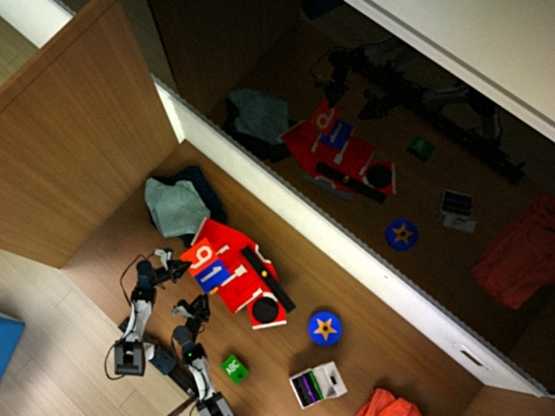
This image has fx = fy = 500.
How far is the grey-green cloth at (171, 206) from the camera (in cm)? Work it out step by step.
Real span ~ 22.1 cm
Edges: (151, 215), (198, 194)
Span in pixels = sqrt((198 - 151)**2 + (215 - 194)**2) = 51 px
Distance from the camera = focal length * real span / span in pixels = 500 * 22.1 / 51 = 216.7 cm
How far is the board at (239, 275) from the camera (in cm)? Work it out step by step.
Real span ~ 23.3 cm
Edges: (220, 297), (259, 254)
Span in pixels = sqrt((259 - 220)**2 + (297 - 254)**2) = 58 px
Distance from the camera = focal length * real span / span in pixels = 500 * 23.3 / 58 = 200.9 cm
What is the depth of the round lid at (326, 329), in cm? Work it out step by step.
Real span ~ 13.0 cm
Edges: (313, 316), (336, 340)
Span in pixels = sqrt((336 - 313)**2 + (340 - 316)**2) = 33 px
Distance from the camera = focal length * real span / span in pixels = 500 * 13.0 / 33 = 197.0 cm
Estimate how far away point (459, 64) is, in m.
0.661
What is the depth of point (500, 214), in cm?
91.0
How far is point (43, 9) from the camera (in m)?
2.278
